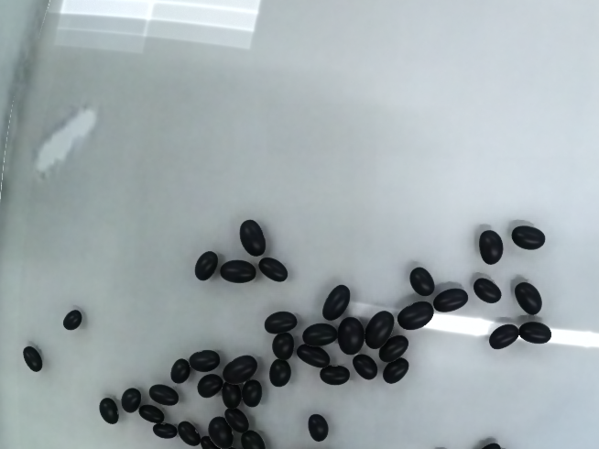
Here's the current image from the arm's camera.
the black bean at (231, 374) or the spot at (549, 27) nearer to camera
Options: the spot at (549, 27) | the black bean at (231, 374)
the spot at (549, 27)
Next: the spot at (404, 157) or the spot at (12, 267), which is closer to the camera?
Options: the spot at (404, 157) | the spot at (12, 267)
the spot at (404, 157)
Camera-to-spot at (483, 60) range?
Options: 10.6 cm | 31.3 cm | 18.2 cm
10.6 cm
